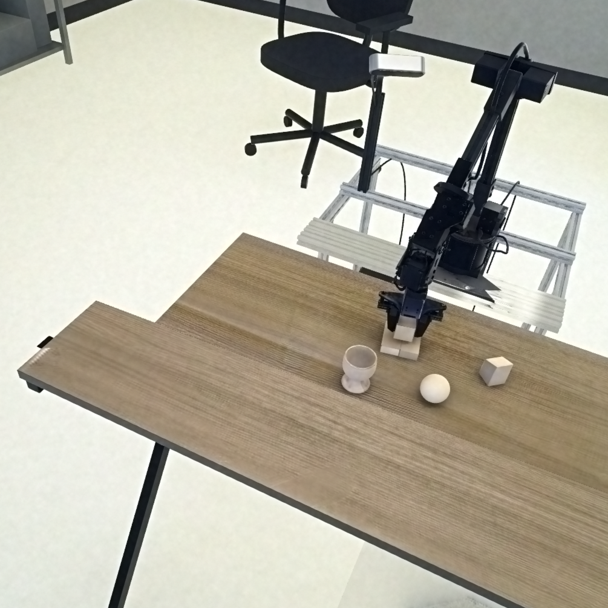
delta depth the point at column 311, row 153 vs the cup near column 354, row 359?
1) 279 cm
2) 179 cm
2) 179 cm
delta depth the point at column 289, row 77 vs the block near column 496, row 369?
1) 37 cm
2) 77 cm
3) 158 cm
3) 158 cm
delta depth the point at column 486, row 186 vs the ball near column 434, row 389?
1) 21 cm
2) 14 cm
3) 32 cm
4) 48 cm
2) 14 cm
delta depth the point at column 293, row 313 vs the point at column 290, row 467?
1) 8 cm
2) 18 cm
3) 37 cm
3) 37 cm
delta depth the point at column 386, row 28 vs the point at column 425, row 554?
1) 169 cm
2) 42 cm
3) 339 cm
4) 85 cm
1) 169 cm
